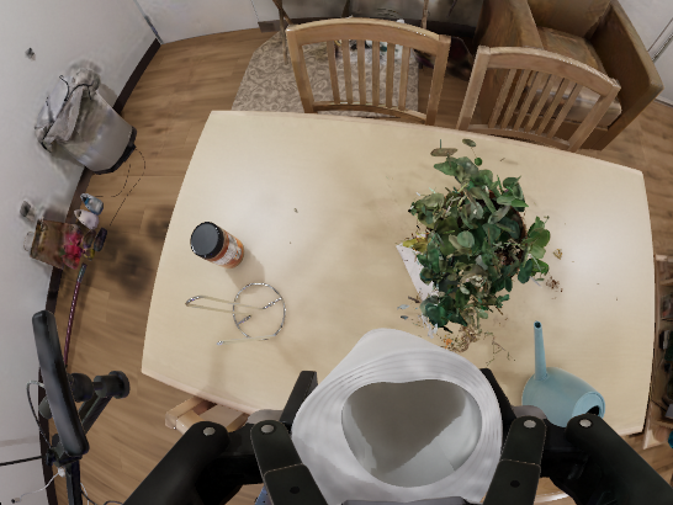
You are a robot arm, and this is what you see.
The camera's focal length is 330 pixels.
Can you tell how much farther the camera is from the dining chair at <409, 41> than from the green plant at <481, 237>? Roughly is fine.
About 24 centimeters
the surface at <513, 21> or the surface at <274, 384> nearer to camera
The surface at <274, 384>
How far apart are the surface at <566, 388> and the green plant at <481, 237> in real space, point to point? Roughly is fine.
About 33 centimeters
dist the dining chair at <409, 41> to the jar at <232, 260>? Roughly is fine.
About 73 centimeters
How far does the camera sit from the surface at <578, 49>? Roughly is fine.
About 113 centimeters
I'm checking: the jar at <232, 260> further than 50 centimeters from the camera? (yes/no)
Yes
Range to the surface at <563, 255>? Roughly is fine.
About 63 centimeters
